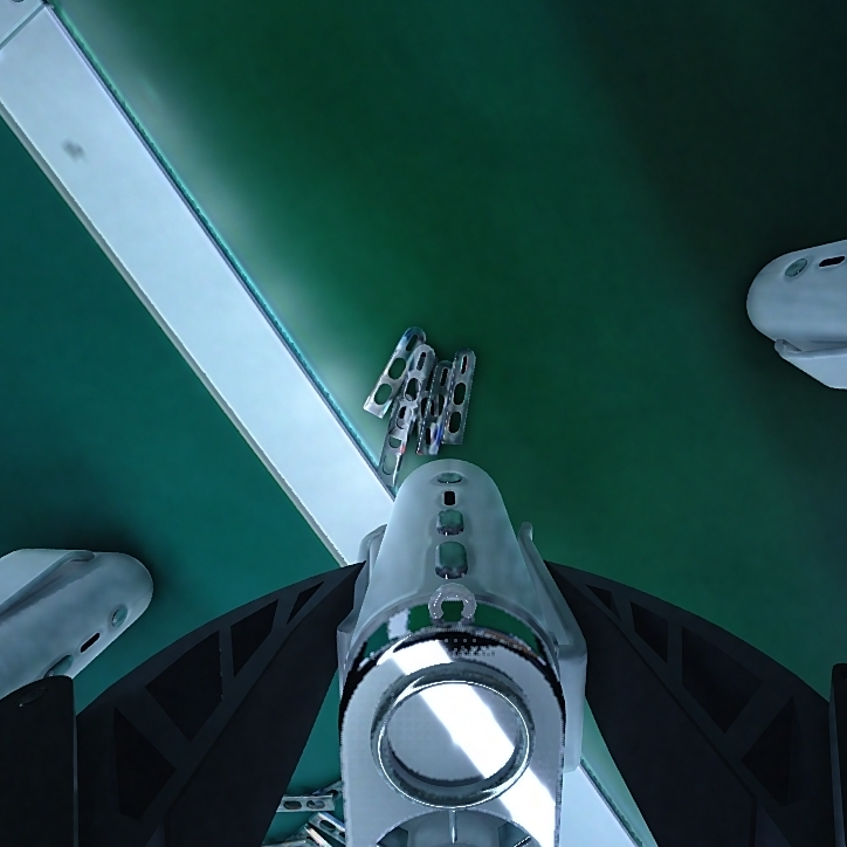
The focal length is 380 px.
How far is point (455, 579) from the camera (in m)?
0.07
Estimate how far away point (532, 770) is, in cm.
6.1
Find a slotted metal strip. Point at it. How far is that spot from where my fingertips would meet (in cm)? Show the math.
Where the fingertips would meet: pixel (454, 600), depth ≈ 11.1 cm
Slotted metal strip: pixel (371, 405), depth ≈ 17.5 cm
Forward = object depth - fingertip depth = 17.5 - 11.1 = 6.4 cm
Right of the fingertips ≈ -3.9 cm
Down from the fingertips ≈ -5.5 cm
Distance = sqrt(forward^2 + right^2 + down^2) = sqrt(6.4^2 + (-3.9)^2 + (-5.5)^2) = 9.3 cm
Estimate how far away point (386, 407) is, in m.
0.18
